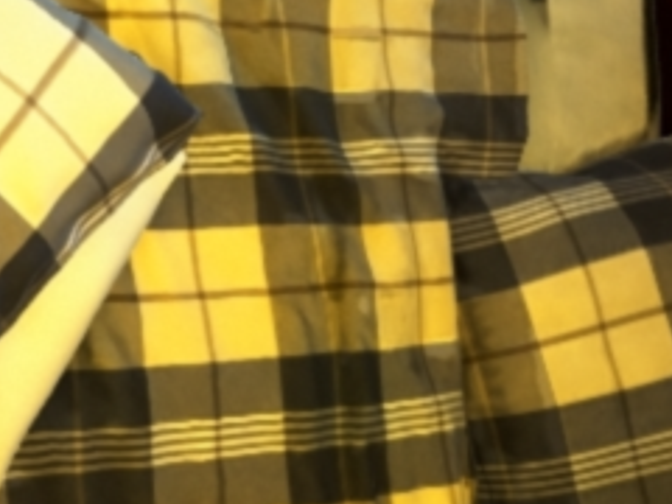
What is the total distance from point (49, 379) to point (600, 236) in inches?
26.89

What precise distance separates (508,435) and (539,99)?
1.470ft

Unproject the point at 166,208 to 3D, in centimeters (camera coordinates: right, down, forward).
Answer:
(-18.5, -4.7, 106.6)

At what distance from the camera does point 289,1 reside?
3.747 ft

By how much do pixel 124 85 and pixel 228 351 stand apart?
355 millimetres

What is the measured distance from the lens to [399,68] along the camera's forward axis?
3.997ft

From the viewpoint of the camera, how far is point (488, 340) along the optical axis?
123.1 centimetres

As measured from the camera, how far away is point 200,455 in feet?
3.44

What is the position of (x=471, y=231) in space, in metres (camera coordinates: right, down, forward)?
(0.159, -0.027, 1.248)

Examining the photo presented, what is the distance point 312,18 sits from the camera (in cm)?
116.0

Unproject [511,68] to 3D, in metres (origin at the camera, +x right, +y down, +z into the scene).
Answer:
(0.215, -0.233, 1.297)

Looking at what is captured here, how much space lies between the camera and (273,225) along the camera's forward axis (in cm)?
110.9

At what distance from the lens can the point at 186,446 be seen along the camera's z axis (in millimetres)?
1041

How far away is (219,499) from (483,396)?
0.35 m

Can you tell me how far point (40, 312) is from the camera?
902mm

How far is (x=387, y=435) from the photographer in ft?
3.77
